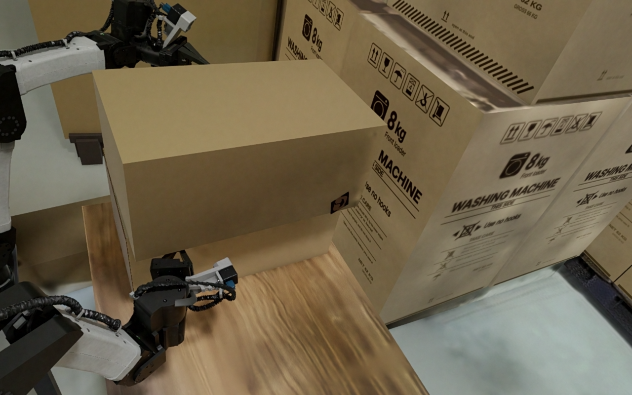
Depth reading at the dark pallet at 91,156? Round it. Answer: It's roughly 2.2 m from the lens.
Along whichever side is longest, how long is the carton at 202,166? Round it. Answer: Probably 0.5 m.
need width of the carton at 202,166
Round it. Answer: 0.3 m, roughly.
